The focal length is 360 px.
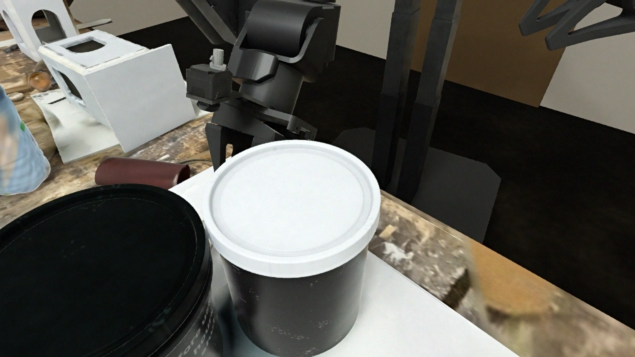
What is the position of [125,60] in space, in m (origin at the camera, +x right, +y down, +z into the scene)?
(-0.250, -0.154, 0.470)

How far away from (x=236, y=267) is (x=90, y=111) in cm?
48.8

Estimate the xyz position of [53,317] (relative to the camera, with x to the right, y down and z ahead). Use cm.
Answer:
(-12.3, 6.4, 16.8)

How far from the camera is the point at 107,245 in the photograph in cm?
20.0

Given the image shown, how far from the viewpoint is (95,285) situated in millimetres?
181

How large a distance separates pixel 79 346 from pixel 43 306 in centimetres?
3.3

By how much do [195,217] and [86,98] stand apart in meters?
0.441

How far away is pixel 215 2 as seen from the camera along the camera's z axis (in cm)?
45.7

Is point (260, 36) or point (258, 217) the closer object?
point (258, 217)

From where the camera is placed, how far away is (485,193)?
118.8 cm

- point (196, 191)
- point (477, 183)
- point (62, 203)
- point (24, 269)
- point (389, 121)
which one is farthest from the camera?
point (477, 183)

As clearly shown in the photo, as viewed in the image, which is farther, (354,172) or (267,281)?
(354,172)

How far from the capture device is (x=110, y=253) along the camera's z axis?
0.642 ft

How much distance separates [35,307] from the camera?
17.2cm

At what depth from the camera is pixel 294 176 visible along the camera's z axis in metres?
0.243

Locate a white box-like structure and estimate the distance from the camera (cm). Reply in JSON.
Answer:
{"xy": [92, 79], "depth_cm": 44.9}

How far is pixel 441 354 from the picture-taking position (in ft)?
0.890

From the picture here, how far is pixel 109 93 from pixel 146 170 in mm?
119
